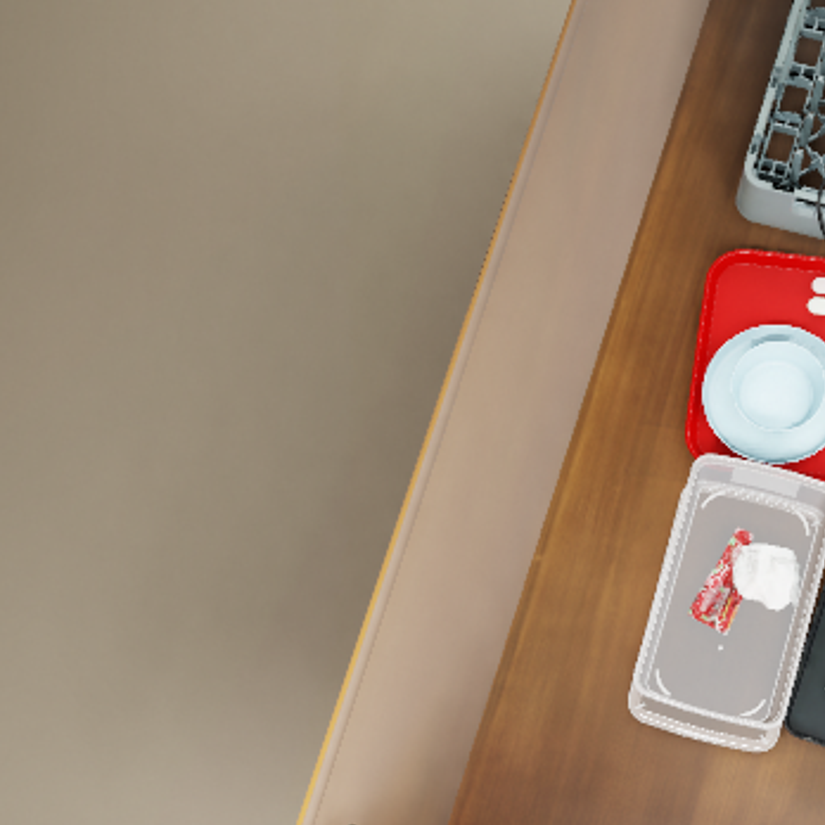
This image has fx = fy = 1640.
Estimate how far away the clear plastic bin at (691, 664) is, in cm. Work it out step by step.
Actual size ~ 32.4 cm
Edge pixels: (704, 715), (769, 464)
Size in pixels = sqrt((769 - 704)**2 + (715 - 464)**2) = 259 px
Depth = focal length * actual size / size in pixels = 1640 * 32.4 / 259 = 205.2 cm
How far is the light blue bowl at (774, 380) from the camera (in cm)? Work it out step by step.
Actual size ~ 11.5 cm
Edge pixels: (778, 341), (778, 430)
Size in pixels = 430 - 341 = 89 px
Depth = focal length * actual size / size in pixels = 1640 * 11.5 / 89 = 211.9 cm
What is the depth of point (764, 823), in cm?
202.5
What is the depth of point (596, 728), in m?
2.07
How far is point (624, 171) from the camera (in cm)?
194.3
